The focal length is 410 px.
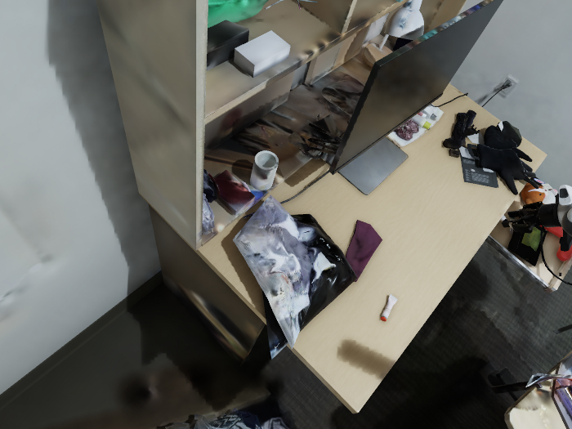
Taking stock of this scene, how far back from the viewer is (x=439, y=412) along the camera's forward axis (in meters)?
1.722

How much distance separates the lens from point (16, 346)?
4.056 ft

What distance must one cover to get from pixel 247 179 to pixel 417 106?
543mm

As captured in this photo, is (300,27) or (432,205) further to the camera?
(432,205)

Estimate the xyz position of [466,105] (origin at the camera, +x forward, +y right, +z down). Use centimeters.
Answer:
(156.3, 69.8, -42.0)

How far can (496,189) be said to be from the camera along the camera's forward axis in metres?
1.376

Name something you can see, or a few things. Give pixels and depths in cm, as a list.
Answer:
- black monitor (368, 167): 131.0 cm
- black glove (484, 163): 138.2 cm
- crumpled plastic bag (321, 248): 109.5 cm
- purple cloth (363, 239): 116.4 cm

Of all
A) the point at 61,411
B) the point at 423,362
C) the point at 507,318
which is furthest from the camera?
the point at 507,318

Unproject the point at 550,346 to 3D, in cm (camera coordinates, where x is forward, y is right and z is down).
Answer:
(197.1, 127.8, 63.9)

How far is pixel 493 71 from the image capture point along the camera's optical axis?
220.5 centimetres

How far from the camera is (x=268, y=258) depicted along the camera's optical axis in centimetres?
100.5

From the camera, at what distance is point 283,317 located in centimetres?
95.4

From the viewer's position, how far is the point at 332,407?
165.3 centimetres

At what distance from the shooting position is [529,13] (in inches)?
76.12

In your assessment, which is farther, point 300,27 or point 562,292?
point 562,292

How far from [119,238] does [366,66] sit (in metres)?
1.080

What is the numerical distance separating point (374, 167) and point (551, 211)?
0.550 m

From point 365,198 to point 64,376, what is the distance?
1.286m
